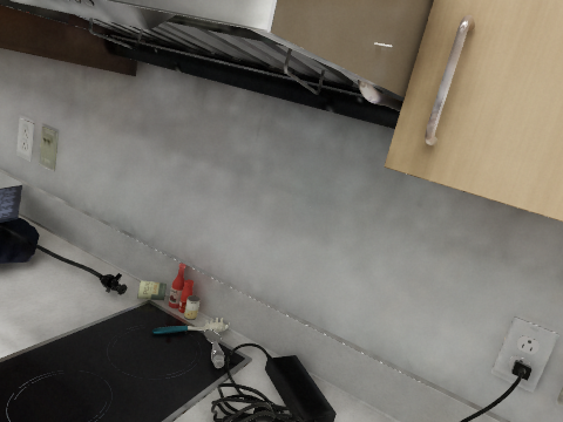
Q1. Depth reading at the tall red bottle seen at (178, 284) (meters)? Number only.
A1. 0.990

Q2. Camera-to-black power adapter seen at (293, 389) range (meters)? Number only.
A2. 0.777

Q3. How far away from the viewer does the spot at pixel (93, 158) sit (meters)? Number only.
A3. 1.157

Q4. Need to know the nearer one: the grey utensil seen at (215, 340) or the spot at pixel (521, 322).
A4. spot at pixel (521, 322)

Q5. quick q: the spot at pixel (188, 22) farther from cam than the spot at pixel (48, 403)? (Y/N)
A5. N.

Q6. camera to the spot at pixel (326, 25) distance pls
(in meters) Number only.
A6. 0.224

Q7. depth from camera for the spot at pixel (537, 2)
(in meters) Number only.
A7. 0.325

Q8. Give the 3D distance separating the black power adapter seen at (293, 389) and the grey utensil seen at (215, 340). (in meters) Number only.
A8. 0.209

